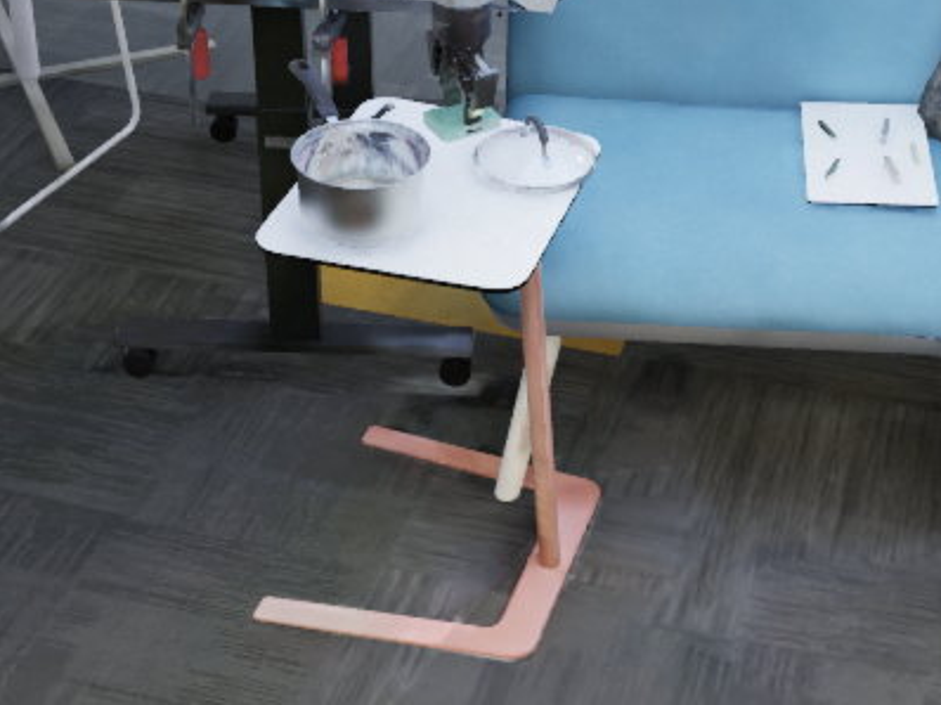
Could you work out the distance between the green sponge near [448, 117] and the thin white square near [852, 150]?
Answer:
2.7 feet
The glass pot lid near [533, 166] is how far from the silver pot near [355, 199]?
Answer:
0.9 feet
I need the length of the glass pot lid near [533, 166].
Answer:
0.5 feet
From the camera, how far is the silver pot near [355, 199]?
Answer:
7.7 feet
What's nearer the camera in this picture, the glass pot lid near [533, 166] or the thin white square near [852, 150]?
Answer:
the glass pot lid
